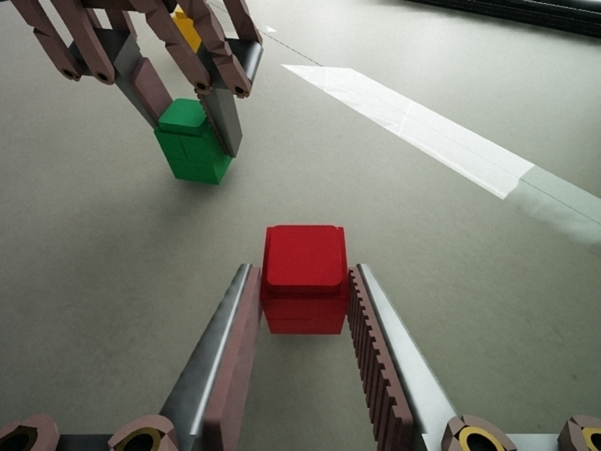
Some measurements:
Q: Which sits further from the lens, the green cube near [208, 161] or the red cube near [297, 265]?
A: the green cube
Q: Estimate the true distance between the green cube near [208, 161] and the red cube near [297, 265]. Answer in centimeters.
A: approximately 11.0 centimeters
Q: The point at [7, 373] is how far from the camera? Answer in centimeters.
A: approximately 13.5 centimeters
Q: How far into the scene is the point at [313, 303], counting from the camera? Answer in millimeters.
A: approximately 104 millimeters
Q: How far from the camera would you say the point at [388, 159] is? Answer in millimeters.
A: approximately 227 millimeters
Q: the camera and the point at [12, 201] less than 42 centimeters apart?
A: yes
